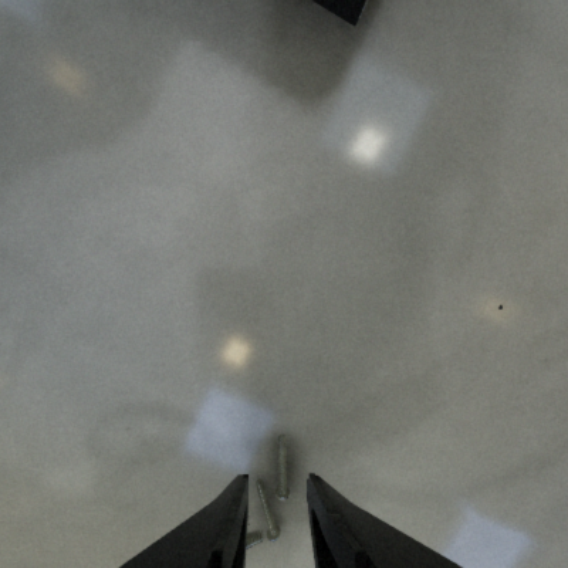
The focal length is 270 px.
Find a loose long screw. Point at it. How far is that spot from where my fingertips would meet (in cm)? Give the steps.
Where the fingertips would meet: pixel (277, 487), depth ~ 12.3 cm
Loose long screw: pixel (283, 492), depth ~ 13.9 cm
Forward = object depth - fingertip depth = 13.9 - 12.3 = 1.6 cm
Right of the fingertips ~ 0.3 cm
Down from the fingertips ~ 1.4 cm
Total distance = sqrt(forward**2 + right**2 + down**2) = sqrt(1.6**2 + 0.3**2 + 1.4**2) = 2.1 cm
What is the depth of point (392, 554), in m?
0.062
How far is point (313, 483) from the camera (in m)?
0.107
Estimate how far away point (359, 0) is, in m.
0.086
